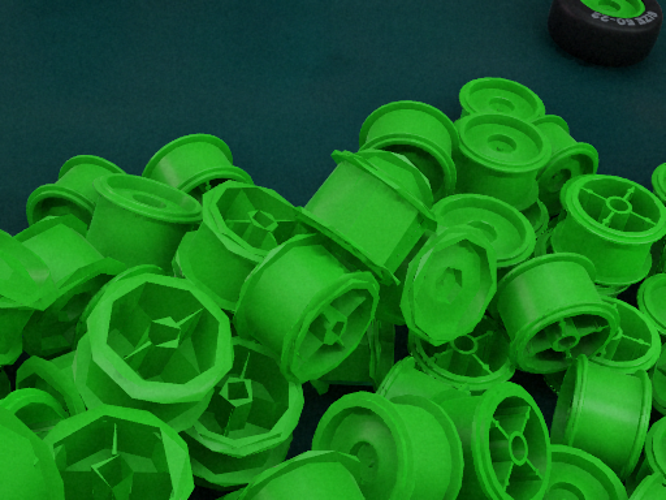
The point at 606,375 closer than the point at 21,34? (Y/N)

Y

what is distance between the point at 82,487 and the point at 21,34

My estimate is 27.8 cm.

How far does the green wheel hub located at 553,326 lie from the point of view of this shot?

33.5 cm, roughly.

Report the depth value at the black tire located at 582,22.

Looks like 50.8 cm.

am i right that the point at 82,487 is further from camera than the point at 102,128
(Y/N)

N

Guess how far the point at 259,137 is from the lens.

It's about 44.6 cm away.

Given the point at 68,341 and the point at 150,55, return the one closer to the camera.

That would be the point at 68,341.

